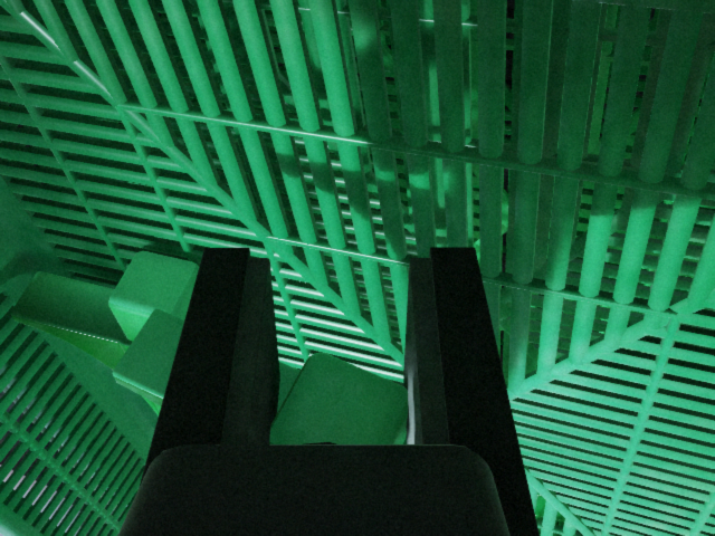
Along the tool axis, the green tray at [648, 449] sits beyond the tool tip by 3.5 cm.
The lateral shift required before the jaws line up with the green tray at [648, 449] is 7.5 cm right.
